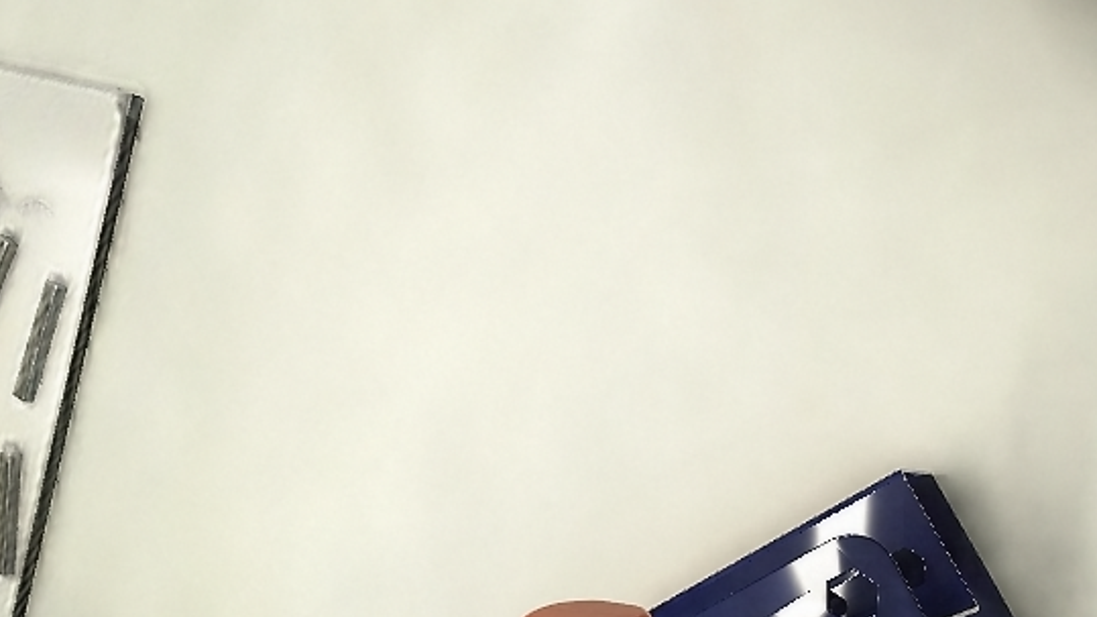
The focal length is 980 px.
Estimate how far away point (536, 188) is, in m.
0.336
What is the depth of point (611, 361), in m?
0.320
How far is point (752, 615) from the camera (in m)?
0.207
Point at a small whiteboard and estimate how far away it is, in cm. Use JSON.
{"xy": [33, 159], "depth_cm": 45.3}
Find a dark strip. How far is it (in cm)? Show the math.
Location: (43, 332)
Edge pixels: (22, 400), (56, 283)
Size in pixels = sqrt((56 - 22)^2 + (400 - 283)^2) = 122 px
Actual size: about 5.6 cm
Distance = focal length * actual size / size in pixels = 980 * 5.6 / 122 = 45.0 cm
